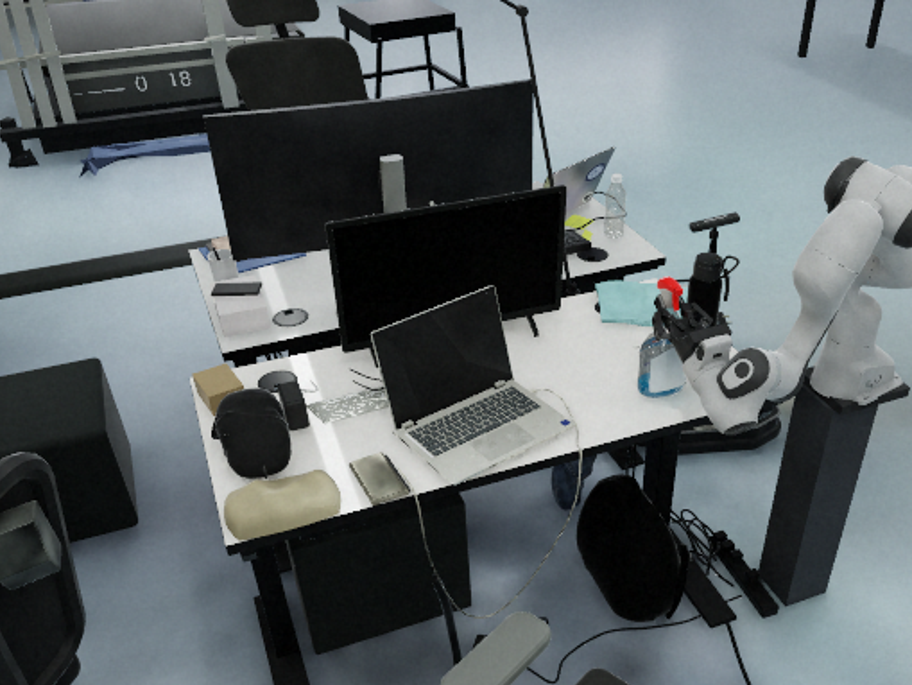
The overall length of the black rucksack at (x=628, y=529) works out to 0.4 m.
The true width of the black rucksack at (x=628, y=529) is 0.3 m.
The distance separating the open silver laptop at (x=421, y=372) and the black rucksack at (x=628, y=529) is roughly 0.8 m.
